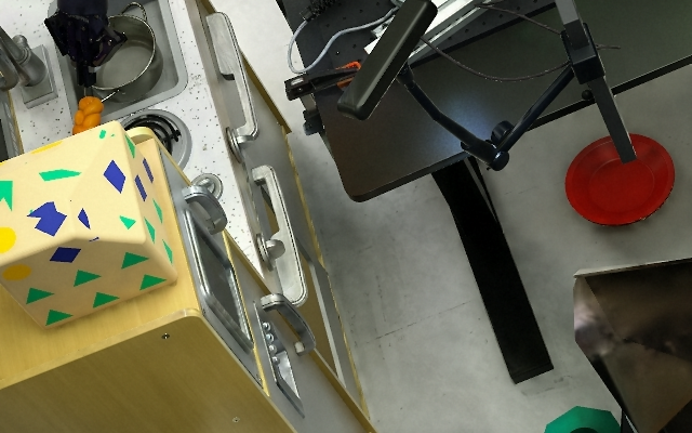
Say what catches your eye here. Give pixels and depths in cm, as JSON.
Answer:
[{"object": "red plate", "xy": [593, 185], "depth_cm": 407.4}, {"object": "grey cable", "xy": [298, 71], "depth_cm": 345.6}]

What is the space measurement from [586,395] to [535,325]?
0.138m

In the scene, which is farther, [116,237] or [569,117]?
[569,117]

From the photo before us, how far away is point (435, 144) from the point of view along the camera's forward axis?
11.113 ft

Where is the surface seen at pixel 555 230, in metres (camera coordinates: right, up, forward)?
(0.337, -0.022, 4.087)

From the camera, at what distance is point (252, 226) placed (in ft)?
11.919

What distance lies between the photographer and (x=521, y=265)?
407.5 centimetres

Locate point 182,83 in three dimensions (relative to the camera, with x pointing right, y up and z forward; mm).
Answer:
(-241, 195, 3727)

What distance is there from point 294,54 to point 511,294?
659mm

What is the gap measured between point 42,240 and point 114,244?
0.084m

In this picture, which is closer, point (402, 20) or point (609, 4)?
point (402, 20)

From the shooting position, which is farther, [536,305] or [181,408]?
[536,305]

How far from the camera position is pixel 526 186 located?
4.140 meters

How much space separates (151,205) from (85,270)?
130 mm

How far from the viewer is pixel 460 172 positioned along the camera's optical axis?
3922 mm

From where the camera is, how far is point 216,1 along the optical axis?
4501 millimetres

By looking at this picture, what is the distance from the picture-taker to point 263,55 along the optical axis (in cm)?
441.7

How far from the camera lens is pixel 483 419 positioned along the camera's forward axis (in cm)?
396.9
